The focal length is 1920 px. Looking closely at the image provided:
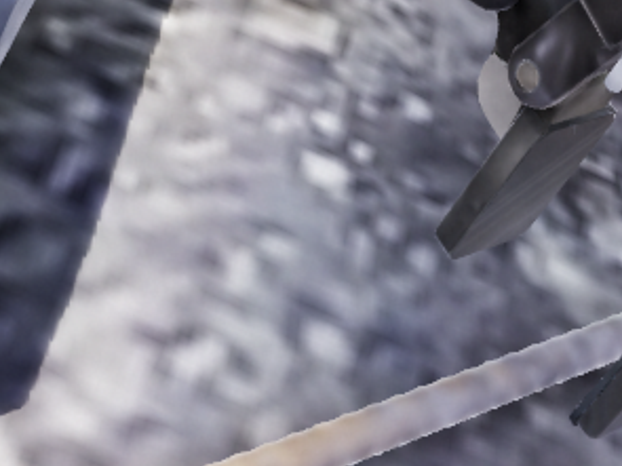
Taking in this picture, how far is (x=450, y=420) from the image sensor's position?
1.122 feet

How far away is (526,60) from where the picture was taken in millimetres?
325

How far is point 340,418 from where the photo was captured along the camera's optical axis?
32.9cm

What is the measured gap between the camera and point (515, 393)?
1.156 feet

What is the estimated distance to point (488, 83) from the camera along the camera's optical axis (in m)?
0.34

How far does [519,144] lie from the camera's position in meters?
0.33

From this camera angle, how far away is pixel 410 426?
1.096ft

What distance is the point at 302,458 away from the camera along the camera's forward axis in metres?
0.32

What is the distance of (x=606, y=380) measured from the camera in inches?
13.04

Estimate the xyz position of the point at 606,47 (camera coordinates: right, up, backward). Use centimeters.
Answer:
(4.8, 3.0, -31.1)
